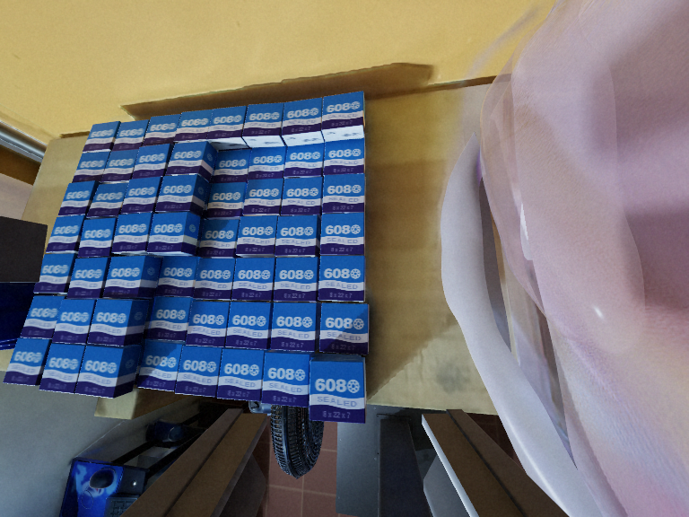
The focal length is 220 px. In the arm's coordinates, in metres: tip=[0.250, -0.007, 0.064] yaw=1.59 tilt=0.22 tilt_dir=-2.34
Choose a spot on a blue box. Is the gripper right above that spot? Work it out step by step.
Blue box: pixel (335, 389)
Spot straight below the gripper: (366, 363)
Error right in the image: about -0.018 m
Error up in the image: about -0.011 m
Image right, in the arm's axes = (cos(yaw), sin(yaw)) = (cos(1.59), sin(1.59)) = (-0.019, 1.000)
Image up, in the arm's axes = (-sin(yaw), cos(yaw)) = (-1.000, -0.019)
Move = error right * image right + error up * image up = -0.018 * (-0.019, 1.000) + (-0.011) * (-1.000, -0.019) = (0.011, -0.018) m
Target = tip + move = (0.250, -0.007) + (0.011, -0.018) = (0.261, -0.025) m
Length of the move = sqrt(0.011^2 + (-0.018)^2) = 0.021 m
Lined up (within 0.02 m)? 0.021 >= 0.02, so no
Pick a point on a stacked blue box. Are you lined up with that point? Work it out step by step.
Stacked blue box: pixel (116, 373)
Spot straight below the gripper: (366, 363)
Error right in the image: about -0.188 m
Error up in the image: about -0.006 m
Image right, in the arm's axes = (cos(yaw), sin(yaw)) = (cos(1.59), sin(1.59)) = (-0.019, 1.000)
Image up, in the arm's axes = (-sin(yaw), cos(yaw)) = (-1.000, -0.019)
Move = error right * image right + error up * image up = -0.188 * (-0.019, 1.000) + (-0.006) * (-1.000, -0.019) = (0.010, -0.188) m
Target = tip + move = (0.250, -0.007) + (0.010, -0.188) = (0.260, -0.195) m
Length of the move = sqrt(0.010^2 + (-0.188)^2) = 0.188 m
Lined up (within 0.02 m)? 0.188 >= 0.02, so no
